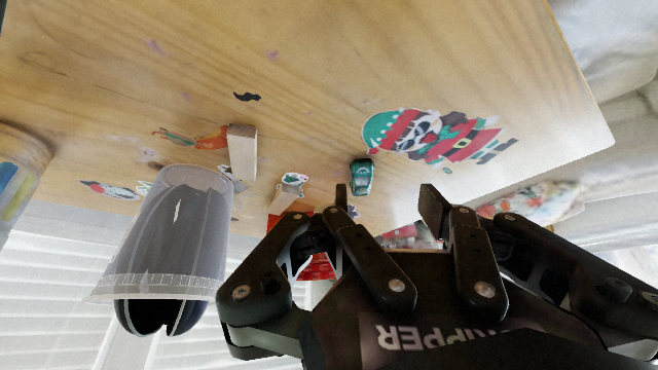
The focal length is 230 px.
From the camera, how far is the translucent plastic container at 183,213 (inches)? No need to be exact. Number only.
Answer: 9
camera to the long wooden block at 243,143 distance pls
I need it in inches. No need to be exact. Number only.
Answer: 8
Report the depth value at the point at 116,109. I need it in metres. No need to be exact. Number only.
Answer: 0.20
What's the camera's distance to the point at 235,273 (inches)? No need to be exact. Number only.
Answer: 3
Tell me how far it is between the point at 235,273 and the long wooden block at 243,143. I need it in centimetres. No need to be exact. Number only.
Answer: 16
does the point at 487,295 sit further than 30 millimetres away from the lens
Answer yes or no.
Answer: Yes.
